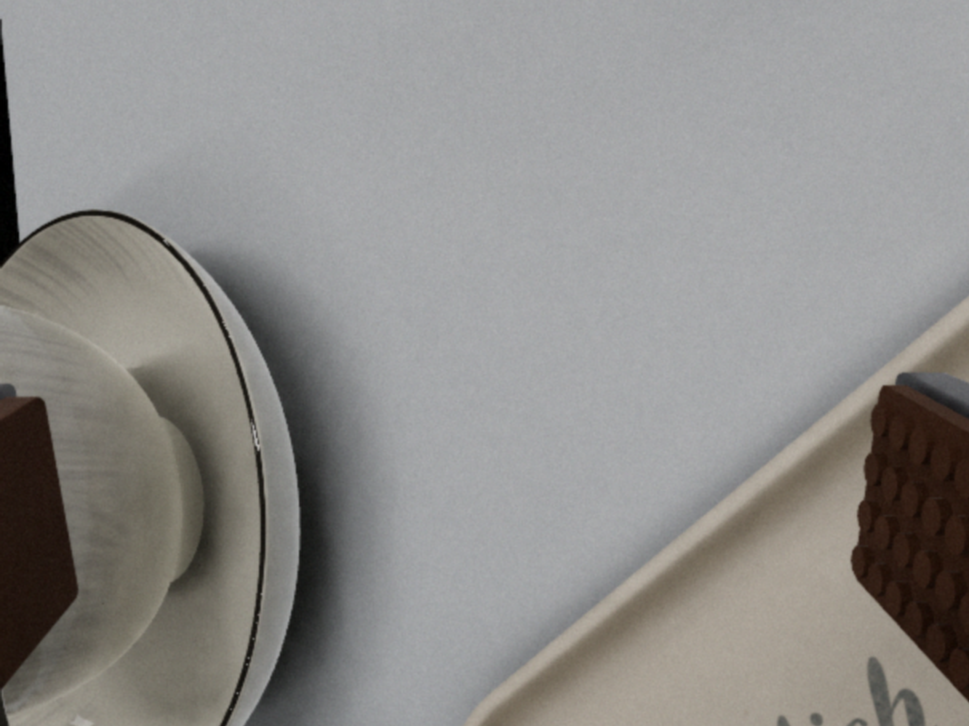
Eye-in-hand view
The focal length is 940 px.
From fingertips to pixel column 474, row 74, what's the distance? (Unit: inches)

6.3 inches

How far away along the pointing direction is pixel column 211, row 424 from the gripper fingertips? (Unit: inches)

7.0 inches

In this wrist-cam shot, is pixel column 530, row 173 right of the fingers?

yes

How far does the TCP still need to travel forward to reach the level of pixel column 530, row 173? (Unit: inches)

5.3 inches

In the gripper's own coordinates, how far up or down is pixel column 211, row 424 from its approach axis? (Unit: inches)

1.9 inches down

